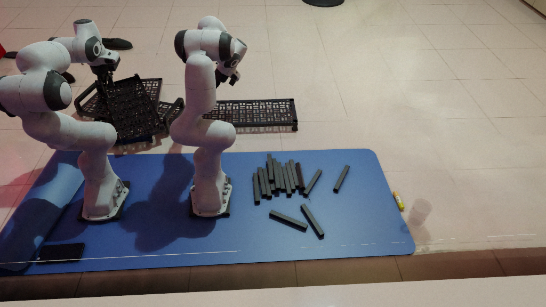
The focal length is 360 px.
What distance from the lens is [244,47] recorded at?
68.54 inches

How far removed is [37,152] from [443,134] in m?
2.117

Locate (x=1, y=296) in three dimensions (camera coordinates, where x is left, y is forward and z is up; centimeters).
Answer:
(96.6, 129.8, -50.8)

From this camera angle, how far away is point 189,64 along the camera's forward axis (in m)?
1.246

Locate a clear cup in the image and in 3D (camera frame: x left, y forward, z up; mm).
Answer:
[420,213], at (-590, 1453, -241)

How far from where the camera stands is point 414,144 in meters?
1.916

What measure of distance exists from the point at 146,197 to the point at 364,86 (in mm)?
1461

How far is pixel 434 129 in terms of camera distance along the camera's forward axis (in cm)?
200.7

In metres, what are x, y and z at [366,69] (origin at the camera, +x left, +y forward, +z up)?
(-0.628, 2.446, 0.567)

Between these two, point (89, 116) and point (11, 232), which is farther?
point (89, 116)

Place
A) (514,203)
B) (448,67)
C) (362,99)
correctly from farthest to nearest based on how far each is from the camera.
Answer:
(448,67) > (362,99) > (514,203)

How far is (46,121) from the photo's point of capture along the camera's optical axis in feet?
3.606

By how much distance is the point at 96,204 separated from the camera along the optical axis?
4.890ft

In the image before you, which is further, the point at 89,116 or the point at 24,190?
the point at 89,116

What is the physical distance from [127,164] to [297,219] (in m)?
0.869

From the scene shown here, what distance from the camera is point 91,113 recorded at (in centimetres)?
198.0

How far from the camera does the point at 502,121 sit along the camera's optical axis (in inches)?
81.32

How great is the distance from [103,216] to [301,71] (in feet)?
4.925
